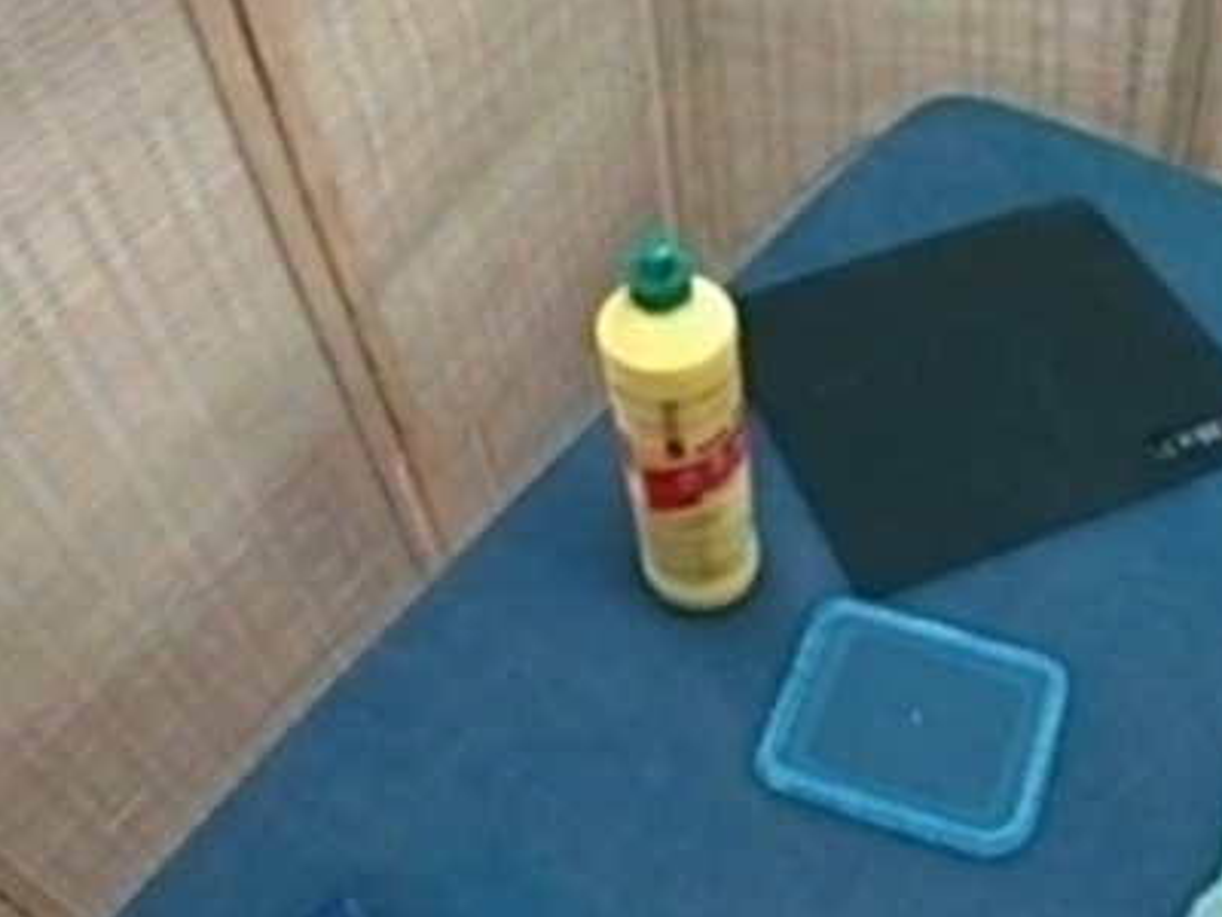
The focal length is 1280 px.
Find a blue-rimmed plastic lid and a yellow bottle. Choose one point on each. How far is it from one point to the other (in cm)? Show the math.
Blue-rimmed plastic lid: at (869, 680), depth: about 64.1 cm
Yellow bottle: at (664, 368), depth: about 54.0 cm
Gap in the image plane: about 18.1 cm
Depth gap = 64.1 - 54.0 = 10.1 cm
Distance = sqrt(gap in the image plane^2 + depth gap^2) = sqrt(18.1^2 + 10.1^2) = 20.7 cm
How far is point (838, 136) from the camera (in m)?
1.231
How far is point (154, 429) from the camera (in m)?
0.826
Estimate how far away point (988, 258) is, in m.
0.836
